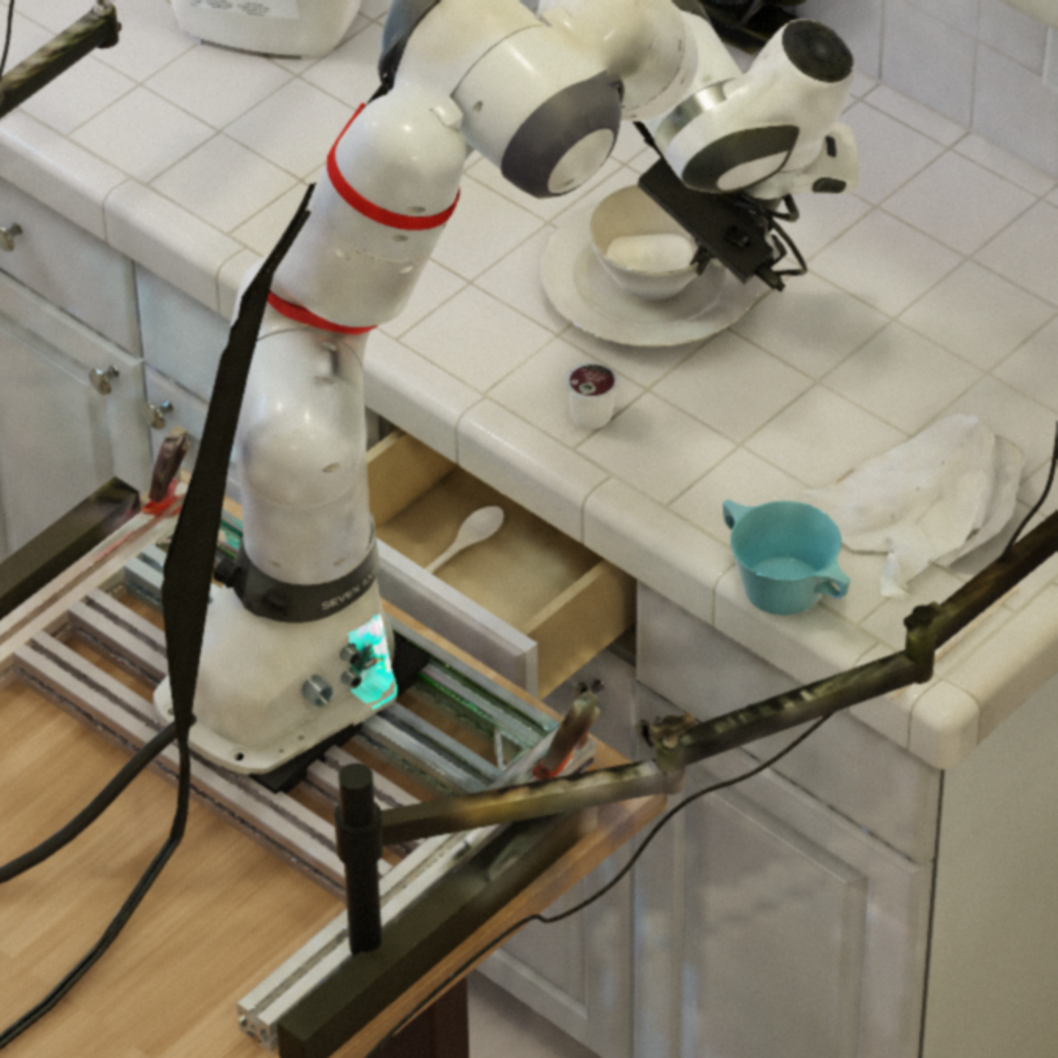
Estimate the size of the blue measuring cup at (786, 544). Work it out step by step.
Real span: about 10.1 cm
Opposite edges: (775, 501), (804, 610)
Span in the image = sqrt((804 - 775)^2 + (610 - 501)^2) = 113 px
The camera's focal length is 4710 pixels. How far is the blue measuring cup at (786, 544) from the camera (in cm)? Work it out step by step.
Depth = focal length * real span / span in the image = 4710 * 10.1 / 113 = 421.0 cm
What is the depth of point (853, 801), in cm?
426.7
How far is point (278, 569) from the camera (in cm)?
405.0
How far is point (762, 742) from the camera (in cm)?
432.1
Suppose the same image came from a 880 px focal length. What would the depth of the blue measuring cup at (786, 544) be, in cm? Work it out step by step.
Depth = focal length * real span / span in the image = 880 * 10.1 / 113 = 78.7 cm
